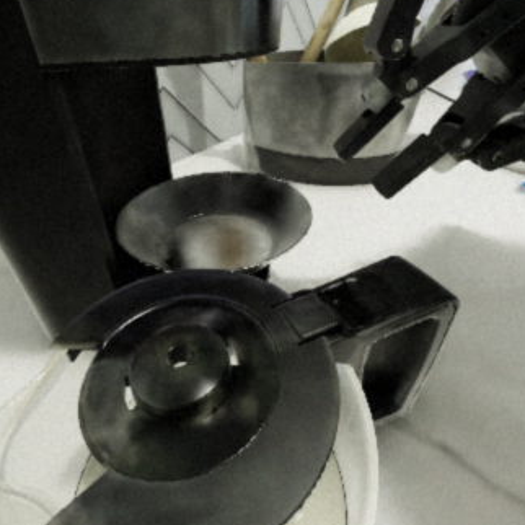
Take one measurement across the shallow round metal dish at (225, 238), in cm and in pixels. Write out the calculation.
Real size ≈ 12.8 cm
Opposite edges: (117, 218), (311, 225)
Size in the image = √((311 - 117)² + (225 - 218)²) = 194 px
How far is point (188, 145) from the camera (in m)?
0.515
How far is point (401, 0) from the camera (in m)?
0.137
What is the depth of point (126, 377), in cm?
10.2
